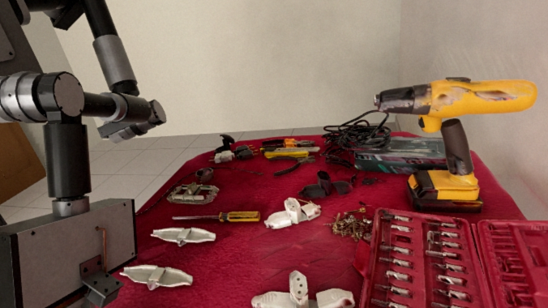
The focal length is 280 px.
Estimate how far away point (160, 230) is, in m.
0.53
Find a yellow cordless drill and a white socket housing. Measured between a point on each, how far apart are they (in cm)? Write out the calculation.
Yellow cordless drill: pixel (491, 95), depth ~ 37.4 cm
White socket housing: pixel (293, 207), depth ~ 50.4 cm
Offset across the image ~ 29.5 cm
Depth offset = 50.4 - 37.4 = 13.0 cm
Total distance = sqrt(offset across the image**2 + depth offset**2) = sqrt(29.5**2 + 13.0**2) = 32.2 cm
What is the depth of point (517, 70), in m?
0.61
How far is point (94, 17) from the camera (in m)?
0.66
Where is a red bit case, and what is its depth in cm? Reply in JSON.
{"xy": [508, 267], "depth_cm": 33.4}
